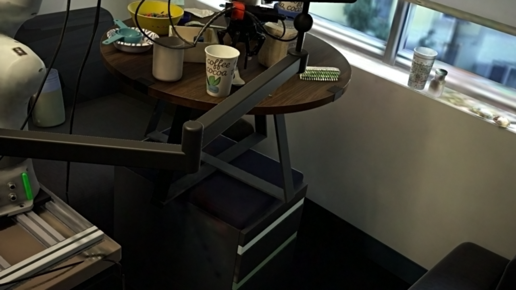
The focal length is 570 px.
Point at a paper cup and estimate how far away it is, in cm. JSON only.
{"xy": [421, 69], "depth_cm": 217.5}
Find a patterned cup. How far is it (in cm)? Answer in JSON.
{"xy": [217, 87], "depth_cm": 144.8}
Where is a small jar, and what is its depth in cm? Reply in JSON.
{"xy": [435, 83], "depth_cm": 216.6}
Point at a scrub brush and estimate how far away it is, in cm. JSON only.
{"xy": [326, 71], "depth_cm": 164.6}
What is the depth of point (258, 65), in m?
1.687
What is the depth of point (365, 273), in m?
2.548
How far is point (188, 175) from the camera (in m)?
1.878
